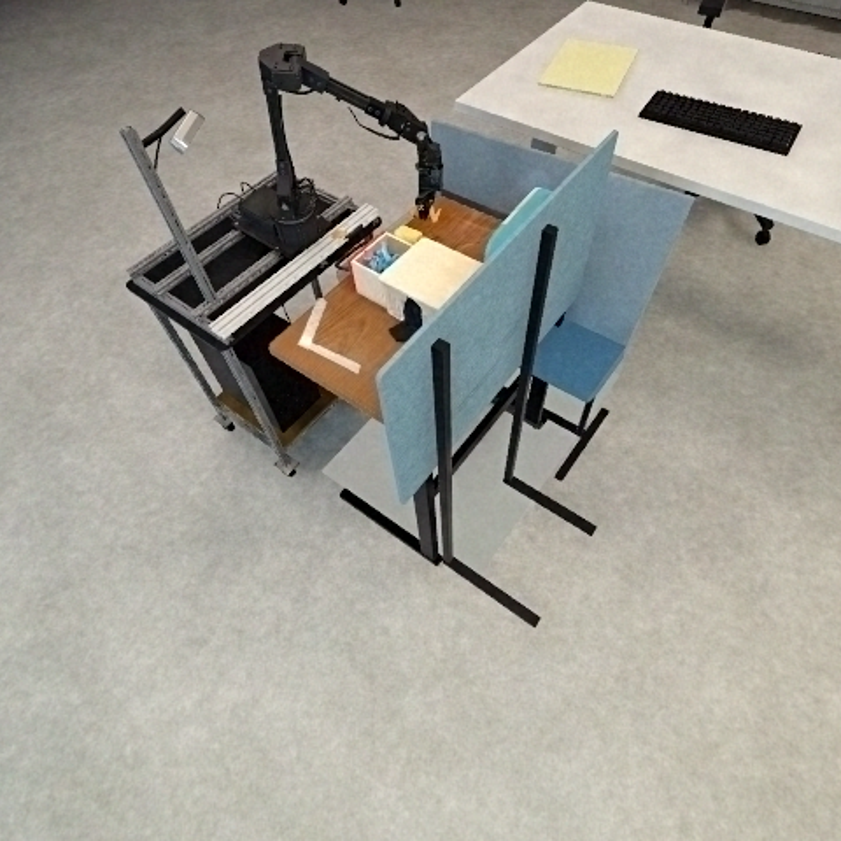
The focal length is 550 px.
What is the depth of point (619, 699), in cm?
132.0
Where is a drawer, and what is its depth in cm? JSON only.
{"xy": [375, 289], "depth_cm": 112.6}
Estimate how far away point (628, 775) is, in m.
1.24
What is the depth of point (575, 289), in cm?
126.3
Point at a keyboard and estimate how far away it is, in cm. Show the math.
Position in the image: (673, 113)
Opposite edges: (647, 103), (795, 140)
Apparent size = √((795 − 647)² + (140 − 103)²) = 153 px
Physical size ≈ 35.4 cm
Depth = focal length × physical size / apparent size = 550 × 35.4 / 153 = 127.3 cm
